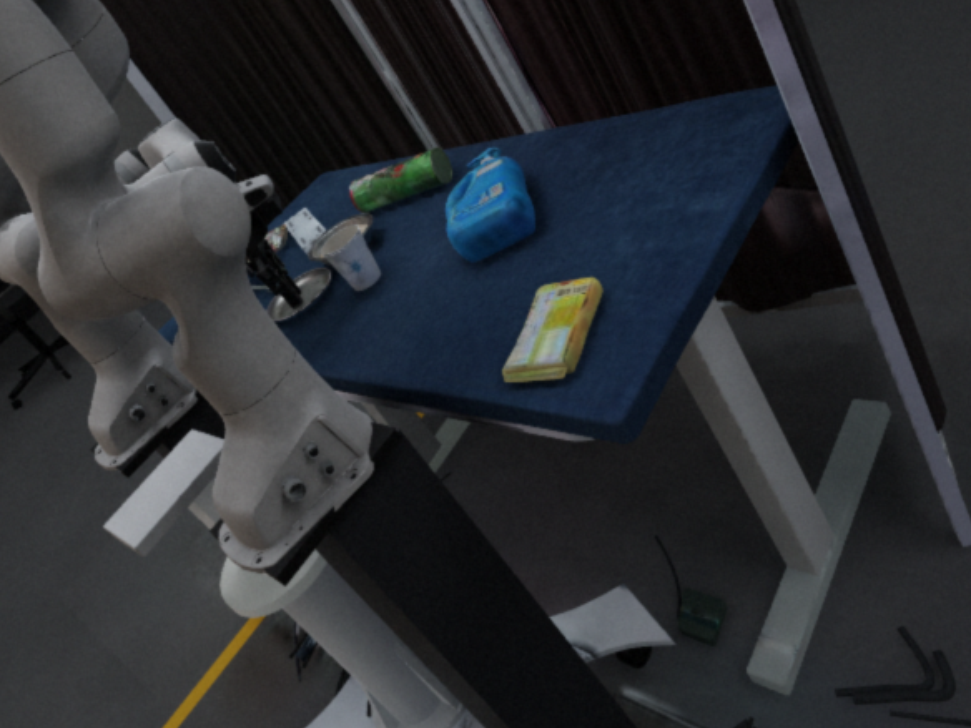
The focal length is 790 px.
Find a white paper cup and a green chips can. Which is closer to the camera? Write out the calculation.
White paper cup: pixel (351, 246), depth: about 123.8 cm
Green chips can: pixel (379, 183), depth: about 146.9 cm
Depths: 123.8 < 146.9
Closer to the camera: white paper cup
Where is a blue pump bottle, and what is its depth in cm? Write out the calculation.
Location: (491, 218)
Opposite edges: (447, 228), (526, 189)
Size in pixels = sqrt((526 - 447)^2 + (228 - 189)^2) = 88 px
Physical size: about 12.8 cm
Distance = focal length * physical size / size in pixels = 790 * 12.8 / 88 = 114.9 cm
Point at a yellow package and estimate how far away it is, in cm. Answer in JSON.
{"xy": [539, 348], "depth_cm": 85.9}
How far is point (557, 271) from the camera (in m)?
1.001
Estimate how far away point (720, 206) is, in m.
0.917
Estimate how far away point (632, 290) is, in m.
0.886
